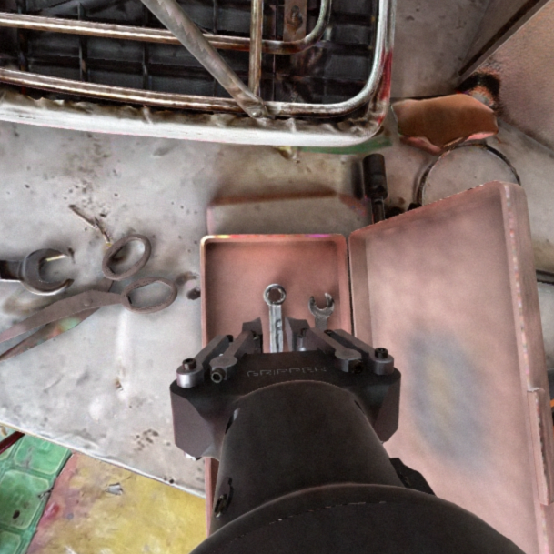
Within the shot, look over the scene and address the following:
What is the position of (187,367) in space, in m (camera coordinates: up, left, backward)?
(-0.034, 0.034, -0.112)

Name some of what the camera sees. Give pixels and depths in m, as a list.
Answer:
- scissors (68, 315): 0.217 m
- brown scrap (419, 125): 0.261 m
- grey open end wrench (325, 313): 0.241 m
- silver combination wrench (274, 337): 0.233 m

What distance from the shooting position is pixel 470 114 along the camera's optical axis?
10.75 inches

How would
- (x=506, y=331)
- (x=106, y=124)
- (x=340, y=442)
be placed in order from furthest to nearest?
(x=106, y=124) → (x=506, y=331) → (x=340, y=442)

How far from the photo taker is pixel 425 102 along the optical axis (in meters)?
0.266

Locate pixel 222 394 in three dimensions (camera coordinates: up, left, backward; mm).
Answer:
(-43, 20, -107)

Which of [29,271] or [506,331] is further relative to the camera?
[29,271]

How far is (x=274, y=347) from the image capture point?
9.15 inches

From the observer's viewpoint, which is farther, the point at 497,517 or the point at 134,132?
the point at 134,132

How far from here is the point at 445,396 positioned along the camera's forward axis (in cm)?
18.0

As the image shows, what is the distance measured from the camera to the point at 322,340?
0.458 ft

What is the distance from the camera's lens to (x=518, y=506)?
0.144m

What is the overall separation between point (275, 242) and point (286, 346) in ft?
0.282

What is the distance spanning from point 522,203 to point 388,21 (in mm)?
163

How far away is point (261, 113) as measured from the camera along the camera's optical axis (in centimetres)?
17.7

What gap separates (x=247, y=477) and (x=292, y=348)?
115mm

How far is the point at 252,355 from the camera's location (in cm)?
13.9

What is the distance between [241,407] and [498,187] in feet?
0.484
